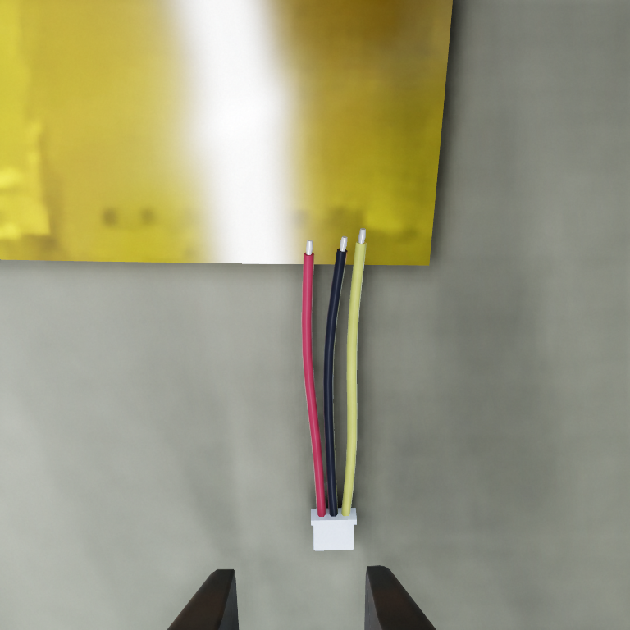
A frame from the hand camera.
The lateral and vertical move bringing the gripper in line with the wired plug seen at 331,520 is 0 centimeters to the right and 1 centimeter up.
The lateral and vertical move bringing the gripper in line with the surface at 579,299 is 4 centimeters to the right and 4 centimeters up.
The lateral and vertical move bringing the gripper in line with the surface at 165,533 is 2 centimeters to the left and 0 centimeters up.
